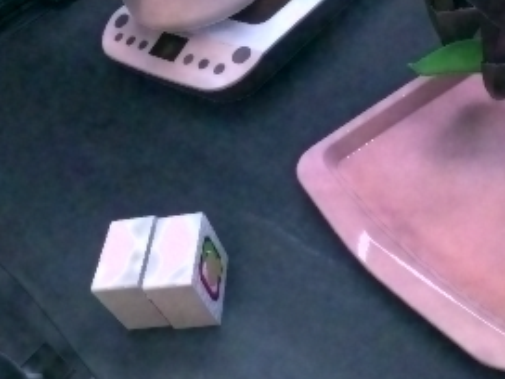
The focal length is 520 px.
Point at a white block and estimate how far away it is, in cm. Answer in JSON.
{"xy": [123, 235], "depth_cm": 23.1}
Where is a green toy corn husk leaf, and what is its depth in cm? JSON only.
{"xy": [455, 62], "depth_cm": 24.5}
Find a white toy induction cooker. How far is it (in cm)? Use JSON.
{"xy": [208, 71], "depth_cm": 32.5}
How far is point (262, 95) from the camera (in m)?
0.339
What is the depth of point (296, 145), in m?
0.300
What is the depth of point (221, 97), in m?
0.325
